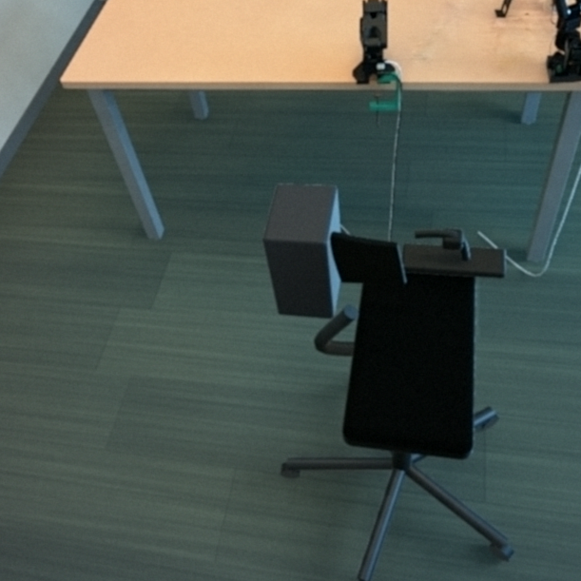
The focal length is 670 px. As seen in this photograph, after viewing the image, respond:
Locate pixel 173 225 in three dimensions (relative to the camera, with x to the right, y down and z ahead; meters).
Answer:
(-0.444, -0.246, 2.519)

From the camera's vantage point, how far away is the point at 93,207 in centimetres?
262.9

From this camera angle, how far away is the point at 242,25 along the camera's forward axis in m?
1.954

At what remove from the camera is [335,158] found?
2.645 m

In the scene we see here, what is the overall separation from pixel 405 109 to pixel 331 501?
166.8 centimetres

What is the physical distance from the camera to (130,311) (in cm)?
229.1

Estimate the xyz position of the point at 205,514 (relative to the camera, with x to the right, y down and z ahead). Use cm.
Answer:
(-23.3, 61.8, 183.2)

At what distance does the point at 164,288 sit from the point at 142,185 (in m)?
0.363

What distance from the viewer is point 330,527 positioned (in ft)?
5.834

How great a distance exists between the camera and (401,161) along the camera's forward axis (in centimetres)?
259.3

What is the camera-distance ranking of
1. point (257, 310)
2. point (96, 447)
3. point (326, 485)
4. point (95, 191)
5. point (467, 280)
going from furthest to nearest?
point (95, 191) → point (257, 310) → point (96, 447) → point (326, 485) → point (467, 280)

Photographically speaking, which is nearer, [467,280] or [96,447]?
[467,280]

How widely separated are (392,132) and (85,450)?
1673 millimetres

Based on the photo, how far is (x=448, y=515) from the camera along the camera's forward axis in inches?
69.52

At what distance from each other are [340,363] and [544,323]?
637 mm

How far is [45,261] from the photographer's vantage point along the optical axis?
248.1cm

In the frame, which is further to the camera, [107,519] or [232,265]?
[232,265]

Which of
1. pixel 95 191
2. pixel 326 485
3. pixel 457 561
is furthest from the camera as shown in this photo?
pixel 95 191

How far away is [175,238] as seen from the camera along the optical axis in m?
2.479

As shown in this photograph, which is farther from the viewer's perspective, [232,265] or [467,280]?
[232,265]

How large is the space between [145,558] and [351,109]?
191.6 centimetres

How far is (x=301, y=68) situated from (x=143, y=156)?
1.189 meters

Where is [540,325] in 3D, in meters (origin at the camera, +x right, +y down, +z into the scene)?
(0.768, 0.108, 2.085)
